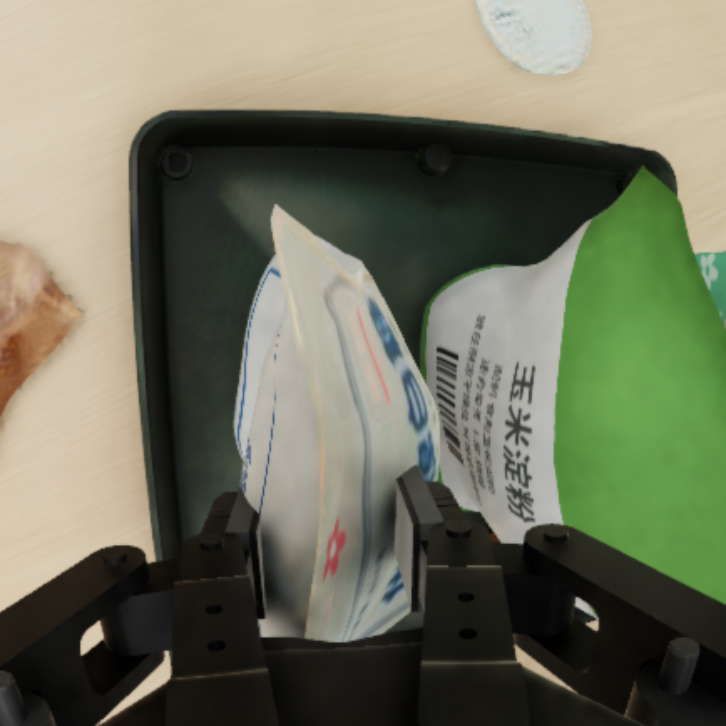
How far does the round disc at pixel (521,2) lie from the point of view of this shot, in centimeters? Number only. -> 27.9
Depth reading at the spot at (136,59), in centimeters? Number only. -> 23.2
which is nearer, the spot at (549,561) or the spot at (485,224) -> spot at (549,561)
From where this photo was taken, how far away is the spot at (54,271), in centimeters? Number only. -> 24.0
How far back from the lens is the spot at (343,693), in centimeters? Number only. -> 7.0
